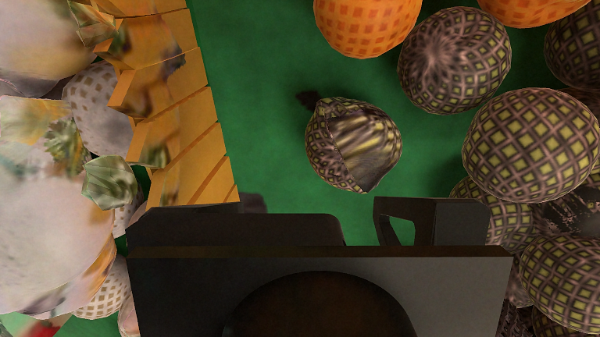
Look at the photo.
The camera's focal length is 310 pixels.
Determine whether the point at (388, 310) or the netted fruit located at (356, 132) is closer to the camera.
The point at (388, 310)
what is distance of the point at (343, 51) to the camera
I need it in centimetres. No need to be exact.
21 cm
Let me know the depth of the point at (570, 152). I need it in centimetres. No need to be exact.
17 cm
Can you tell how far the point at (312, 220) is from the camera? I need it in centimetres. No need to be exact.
10 cm
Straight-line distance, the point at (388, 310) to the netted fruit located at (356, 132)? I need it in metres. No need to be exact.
0.16 m
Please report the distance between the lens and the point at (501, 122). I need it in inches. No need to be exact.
7 in
